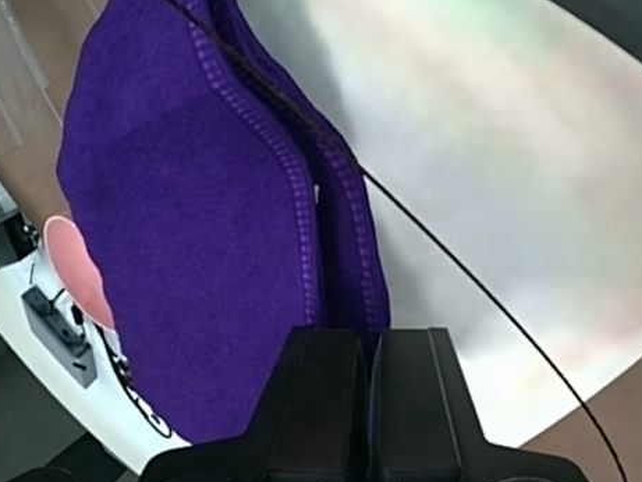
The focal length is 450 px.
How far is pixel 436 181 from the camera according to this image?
87 mm

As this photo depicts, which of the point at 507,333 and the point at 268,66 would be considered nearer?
the point at 268,66

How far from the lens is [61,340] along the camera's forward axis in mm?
644

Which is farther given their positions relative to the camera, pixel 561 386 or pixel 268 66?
pixel 561 386

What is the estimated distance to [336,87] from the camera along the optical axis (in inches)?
3.41

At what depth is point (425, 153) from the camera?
0.085 meters

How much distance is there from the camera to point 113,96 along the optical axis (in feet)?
0.264

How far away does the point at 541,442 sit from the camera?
328 mm

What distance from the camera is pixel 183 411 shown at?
0.154 metres

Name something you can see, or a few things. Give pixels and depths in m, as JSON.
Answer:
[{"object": "gray electronic box", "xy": [53, 326], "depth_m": 0.649}]

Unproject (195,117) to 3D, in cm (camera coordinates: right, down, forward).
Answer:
(-2.4, -2.3, 8.1)

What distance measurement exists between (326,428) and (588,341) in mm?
67

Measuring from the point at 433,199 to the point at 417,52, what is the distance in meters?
0.030

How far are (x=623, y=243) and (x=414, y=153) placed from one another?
1.85 inches

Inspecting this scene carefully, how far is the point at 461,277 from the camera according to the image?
0.316ft

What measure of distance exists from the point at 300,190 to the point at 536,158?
5.0cm

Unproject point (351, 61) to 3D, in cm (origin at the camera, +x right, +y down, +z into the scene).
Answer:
(0.5, -3.5, 8.2)
